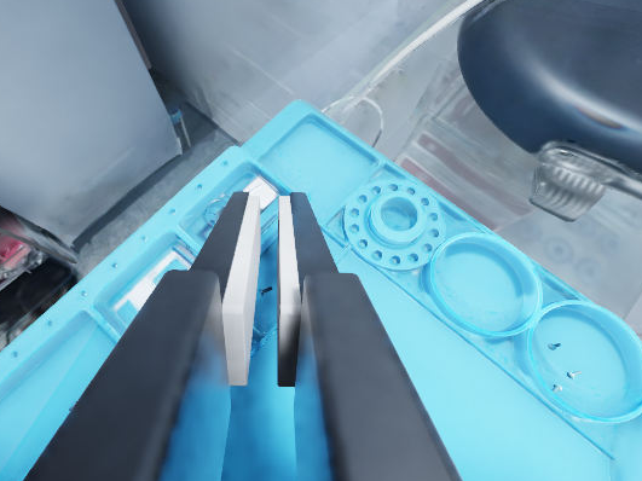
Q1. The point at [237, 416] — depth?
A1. 3.9 inches

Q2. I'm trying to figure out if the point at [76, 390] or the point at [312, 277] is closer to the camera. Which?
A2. the point at [312, 277]

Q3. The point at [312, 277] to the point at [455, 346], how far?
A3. 3.9 inches

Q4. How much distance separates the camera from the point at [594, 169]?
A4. 5.6 inches

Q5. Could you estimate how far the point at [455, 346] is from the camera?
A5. 4.6 inches

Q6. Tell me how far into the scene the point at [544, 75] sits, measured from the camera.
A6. 5.6 inches

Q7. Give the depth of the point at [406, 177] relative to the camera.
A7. 5.4 inches

